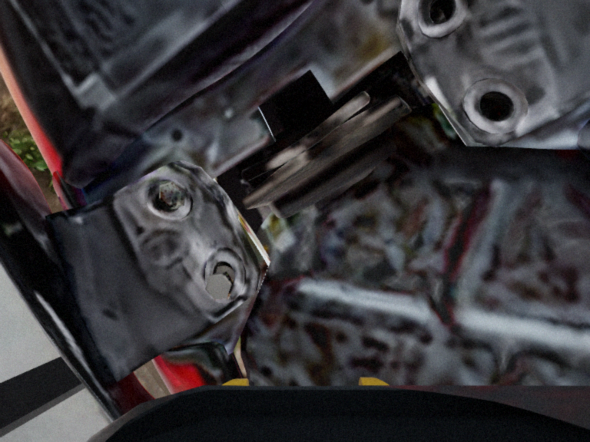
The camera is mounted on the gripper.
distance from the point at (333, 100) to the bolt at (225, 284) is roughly 8cm
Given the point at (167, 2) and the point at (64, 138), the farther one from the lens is the point at (64, 138).
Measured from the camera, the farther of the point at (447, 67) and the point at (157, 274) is the point at (157, 274).
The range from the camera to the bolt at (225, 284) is 18cm.
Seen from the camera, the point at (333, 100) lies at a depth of 18cm.
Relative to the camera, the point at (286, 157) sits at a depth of 18cm.
